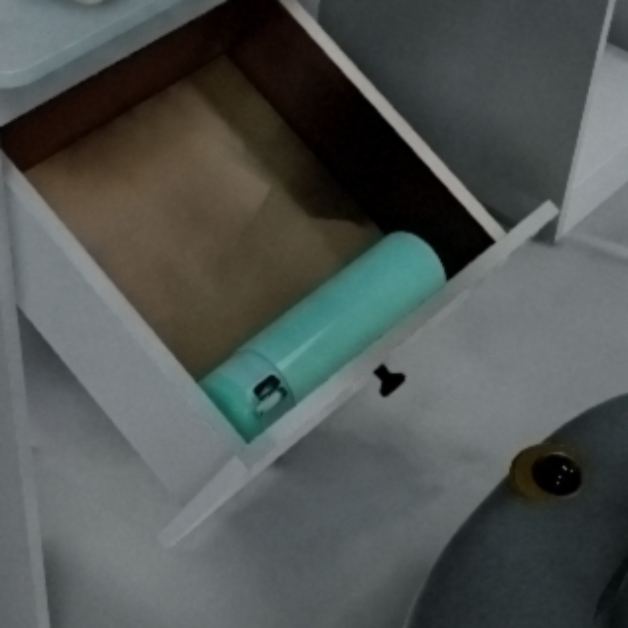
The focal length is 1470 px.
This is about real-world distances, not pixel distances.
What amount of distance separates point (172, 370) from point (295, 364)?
0.369ft

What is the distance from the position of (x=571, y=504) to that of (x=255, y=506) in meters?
0.42

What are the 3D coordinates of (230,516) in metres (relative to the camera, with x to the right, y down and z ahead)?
(-0.088, 0.210, 1.555)

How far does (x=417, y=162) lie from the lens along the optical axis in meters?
1.15

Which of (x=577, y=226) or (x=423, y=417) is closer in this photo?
(x=423, y=417)

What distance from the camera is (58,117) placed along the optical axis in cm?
107.0

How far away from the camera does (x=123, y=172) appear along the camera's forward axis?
3.787ft

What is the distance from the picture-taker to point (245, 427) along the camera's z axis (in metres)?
1.04

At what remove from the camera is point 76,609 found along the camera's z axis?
4.807 feet

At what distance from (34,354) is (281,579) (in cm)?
40.9

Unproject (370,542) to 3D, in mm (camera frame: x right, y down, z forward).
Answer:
(57, 234, 1544)

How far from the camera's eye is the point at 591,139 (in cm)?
190.6

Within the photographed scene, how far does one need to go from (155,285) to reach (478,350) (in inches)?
27.50

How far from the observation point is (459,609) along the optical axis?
118.7cm

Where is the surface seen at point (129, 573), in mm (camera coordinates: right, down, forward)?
(-186, 260, 1498)

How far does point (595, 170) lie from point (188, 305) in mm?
880

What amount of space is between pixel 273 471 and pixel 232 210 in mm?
491

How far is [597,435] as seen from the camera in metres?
1.31

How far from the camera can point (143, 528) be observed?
153.7 centimetres
